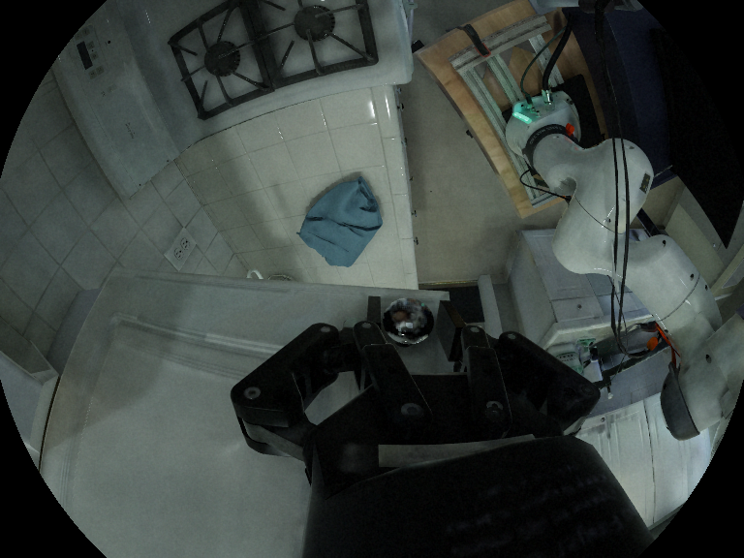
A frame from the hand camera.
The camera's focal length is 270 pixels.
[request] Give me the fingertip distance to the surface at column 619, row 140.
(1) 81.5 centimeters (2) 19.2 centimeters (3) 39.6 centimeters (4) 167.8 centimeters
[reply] (3)
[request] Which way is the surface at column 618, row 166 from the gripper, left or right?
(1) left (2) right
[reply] (2)
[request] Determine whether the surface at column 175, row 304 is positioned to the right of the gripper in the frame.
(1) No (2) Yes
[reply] (1)
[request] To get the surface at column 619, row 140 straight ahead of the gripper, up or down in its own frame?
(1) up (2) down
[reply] (1)
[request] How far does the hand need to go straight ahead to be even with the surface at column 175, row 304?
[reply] 1.3 centimeters.
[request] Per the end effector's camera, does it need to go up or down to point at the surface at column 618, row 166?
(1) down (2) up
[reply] (2)
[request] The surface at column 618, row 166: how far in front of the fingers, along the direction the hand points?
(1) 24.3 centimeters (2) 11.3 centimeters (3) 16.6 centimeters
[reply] (2)
